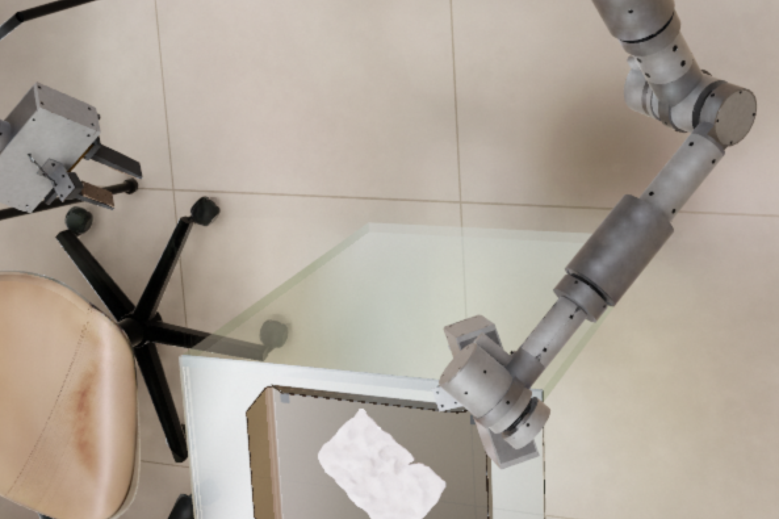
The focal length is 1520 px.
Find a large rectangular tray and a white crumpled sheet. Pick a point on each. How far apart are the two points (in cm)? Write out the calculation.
Large rectangular tray: pixel (293, 505), depth ≈ 218.4 cm
White crumpled sheet: pixel (357, 464), depth ≈ 210.7 cm
Offset across the image ≈ 11.2 cm
Depth offset = 218.4 - 210.7 = 7.7 cm
Total distance = √(offset across the image² + depth offset²) = √(11.2² + 7.7²) = 13.6 cm
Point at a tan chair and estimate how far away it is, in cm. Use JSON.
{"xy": [38, 431], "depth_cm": 264.2}
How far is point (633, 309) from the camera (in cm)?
266.4
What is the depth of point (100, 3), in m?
2.990
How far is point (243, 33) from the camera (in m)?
2.866
